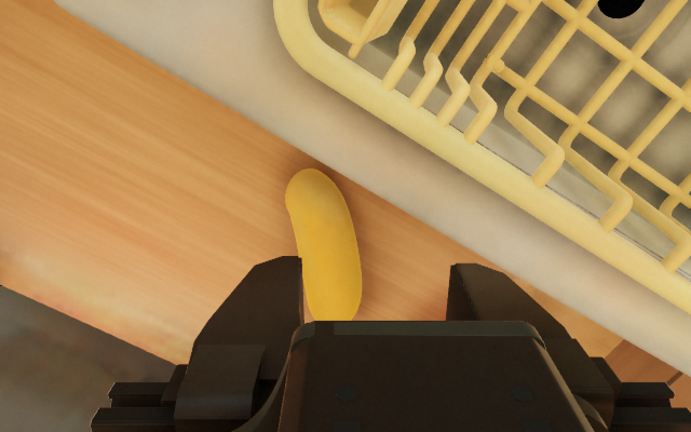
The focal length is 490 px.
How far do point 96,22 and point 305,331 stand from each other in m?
0.108

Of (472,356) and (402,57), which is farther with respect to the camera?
(402,57)

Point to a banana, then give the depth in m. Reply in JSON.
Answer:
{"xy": [320, 241], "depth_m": 0.206}

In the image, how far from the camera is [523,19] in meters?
0.149

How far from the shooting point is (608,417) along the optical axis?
7.5 cm

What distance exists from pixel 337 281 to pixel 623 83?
0.134 metres

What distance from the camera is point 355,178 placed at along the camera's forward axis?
137 millimetres

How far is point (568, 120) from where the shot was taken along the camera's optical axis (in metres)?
0.173

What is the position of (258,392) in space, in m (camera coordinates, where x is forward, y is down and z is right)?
(0.081, 0.029, -0.014)

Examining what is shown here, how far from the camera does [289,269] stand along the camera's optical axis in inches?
4.52

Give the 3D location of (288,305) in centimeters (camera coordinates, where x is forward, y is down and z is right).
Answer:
(10.0, 1.8, -1.2)

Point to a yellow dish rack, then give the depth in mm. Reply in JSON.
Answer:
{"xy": [468, 158], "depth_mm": 126}

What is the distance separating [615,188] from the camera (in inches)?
5.40

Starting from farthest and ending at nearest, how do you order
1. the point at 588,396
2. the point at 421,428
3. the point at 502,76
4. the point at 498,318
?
the point at 502,76 > the point at 498,318 > the point at 588,396 > the point at 421,428

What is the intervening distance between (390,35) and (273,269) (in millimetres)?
100

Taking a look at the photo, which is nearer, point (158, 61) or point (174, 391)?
point (174, 391)

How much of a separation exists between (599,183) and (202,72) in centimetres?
11.7

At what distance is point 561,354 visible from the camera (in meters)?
0.083

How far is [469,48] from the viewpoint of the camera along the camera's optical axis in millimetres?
153
